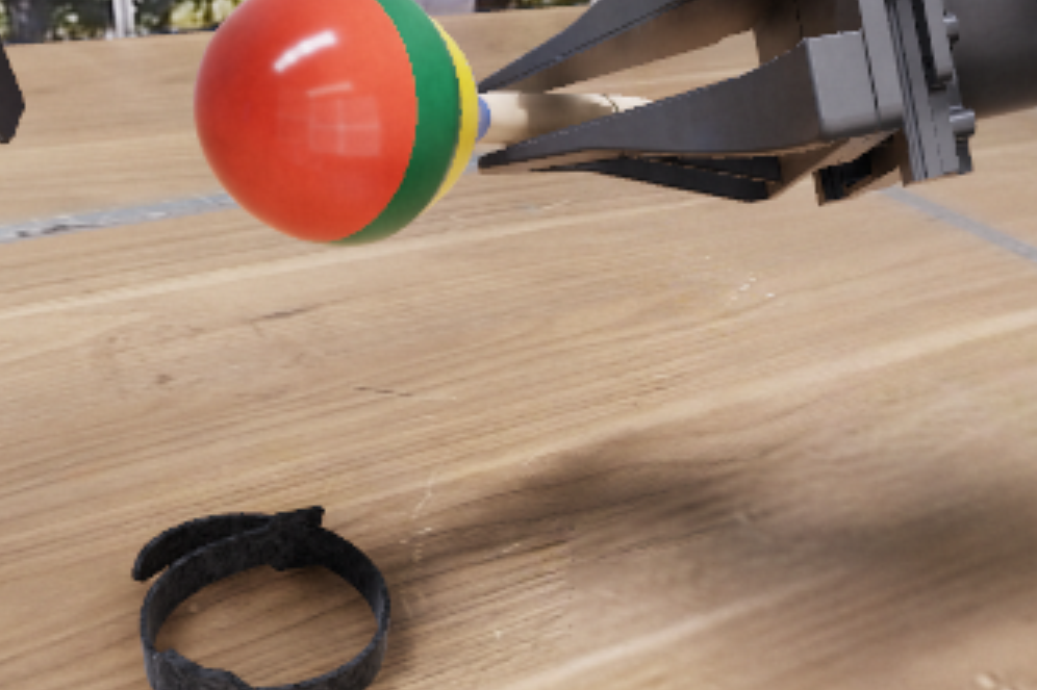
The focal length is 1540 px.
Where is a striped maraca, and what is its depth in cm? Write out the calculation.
Location: (348, 70)
Opposite edges: (350, 246), (446, 34)
Size in pixels = sqrt((446 - 350)^2 + (246 - 34)^2) = 233 px
Physical size: about 5.0 cm
Distance from the camera = focal length * physical size / size in pixels = 1540 * 5.0 / 233 = 33.0 cm
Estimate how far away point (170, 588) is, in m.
0.436
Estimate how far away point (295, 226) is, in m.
0.331
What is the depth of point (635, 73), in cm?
97.1
